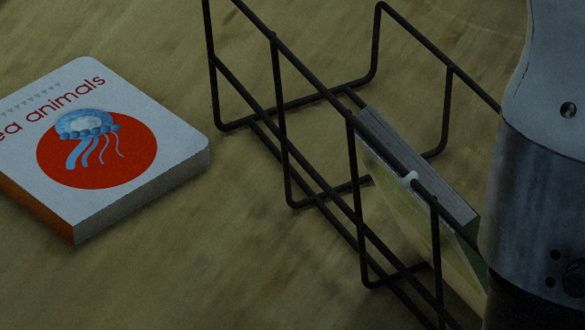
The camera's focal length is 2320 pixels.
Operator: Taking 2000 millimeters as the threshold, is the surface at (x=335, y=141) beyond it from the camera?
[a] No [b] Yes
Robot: a
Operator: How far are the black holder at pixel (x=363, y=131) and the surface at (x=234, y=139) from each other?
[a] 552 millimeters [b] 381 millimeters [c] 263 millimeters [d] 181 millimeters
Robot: d
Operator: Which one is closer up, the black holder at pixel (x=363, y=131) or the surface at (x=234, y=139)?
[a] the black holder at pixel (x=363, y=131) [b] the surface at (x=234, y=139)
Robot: a
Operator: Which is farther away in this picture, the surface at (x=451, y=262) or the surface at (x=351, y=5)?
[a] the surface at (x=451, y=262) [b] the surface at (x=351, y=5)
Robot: b
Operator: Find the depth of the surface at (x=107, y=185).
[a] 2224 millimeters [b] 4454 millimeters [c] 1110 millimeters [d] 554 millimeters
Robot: c
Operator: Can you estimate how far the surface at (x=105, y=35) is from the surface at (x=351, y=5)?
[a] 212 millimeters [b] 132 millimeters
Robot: b
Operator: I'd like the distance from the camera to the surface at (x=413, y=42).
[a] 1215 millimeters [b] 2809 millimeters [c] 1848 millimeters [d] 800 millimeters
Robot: a
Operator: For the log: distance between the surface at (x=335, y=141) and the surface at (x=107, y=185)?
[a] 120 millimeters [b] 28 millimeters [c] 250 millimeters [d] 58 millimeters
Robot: a
